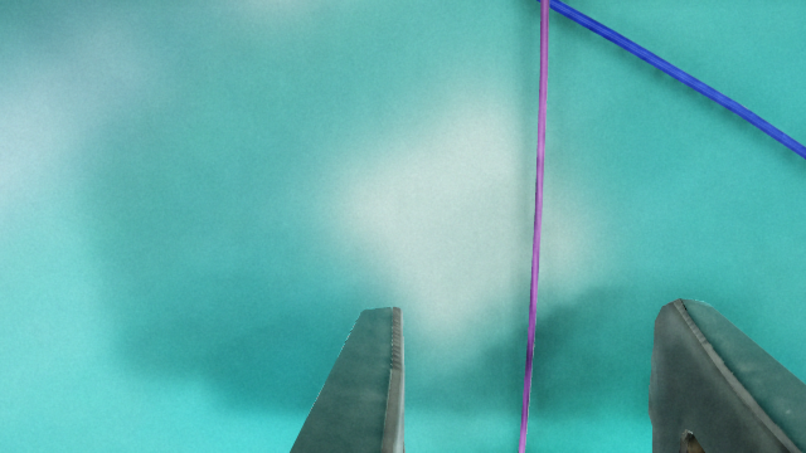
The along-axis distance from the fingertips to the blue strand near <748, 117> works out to 0.015m.
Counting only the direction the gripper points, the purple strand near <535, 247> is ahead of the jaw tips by 0.011m.
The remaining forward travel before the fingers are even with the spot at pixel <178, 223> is 0.015m.
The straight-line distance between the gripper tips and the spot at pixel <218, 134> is 0.046m.
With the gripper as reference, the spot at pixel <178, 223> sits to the left.
